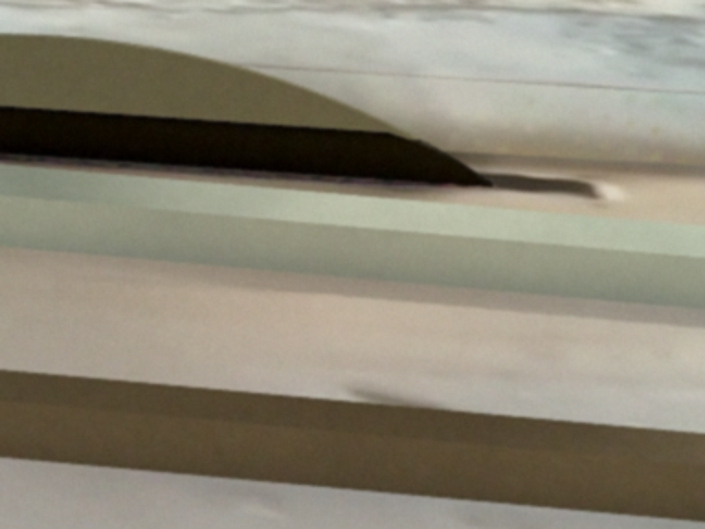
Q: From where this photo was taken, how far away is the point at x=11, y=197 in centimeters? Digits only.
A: 64.5
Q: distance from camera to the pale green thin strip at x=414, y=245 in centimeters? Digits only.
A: 64.2
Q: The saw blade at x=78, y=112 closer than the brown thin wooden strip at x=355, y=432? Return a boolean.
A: false
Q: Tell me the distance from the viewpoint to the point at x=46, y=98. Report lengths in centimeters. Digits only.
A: 68.5
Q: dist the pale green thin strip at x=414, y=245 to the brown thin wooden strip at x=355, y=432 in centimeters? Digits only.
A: 8.0
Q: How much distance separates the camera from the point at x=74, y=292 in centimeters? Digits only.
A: 63.4
